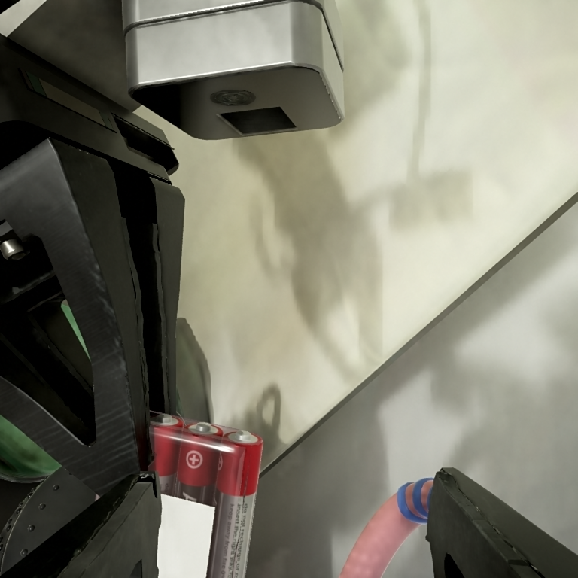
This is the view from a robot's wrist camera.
How far from the surface at (x=415, y=489) is the surface at (x=101, y=428)?
A) 69 millimeters
B) 313 millimeters
C) 147 millimeters
D) 664 millimeters
Answer: C) 147 millimeters
Report the point-to-point distance between the surface at (x=12, y=226) and the surface at (x=75, y=521).
A) 138 millimeters
B) 67 millimeters
Answer: B) 67 millimeters
What's the depth of the surface at (x=292, y=328) in this frame?
A) 186 millimeters
B) 837 millimeters
C) 394 millimeters
Answer: C) 394 millimeters
